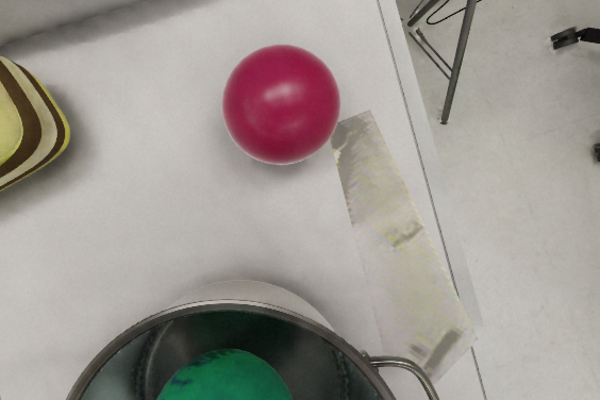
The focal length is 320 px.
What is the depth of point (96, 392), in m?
0.118
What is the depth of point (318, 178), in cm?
16.0
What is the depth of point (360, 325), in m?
0.157
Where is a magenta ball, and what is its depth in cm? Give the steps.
Position in the image: (284, 113)
Opposite edges: (280, 44), (280, 164)
Size in the image = 164 - 44 = 120 px
Physical size ≈ 4.6 cm
Distance = focal length * physical size / size in the image = 320 * 4.6 / 120 = 12.3 cm
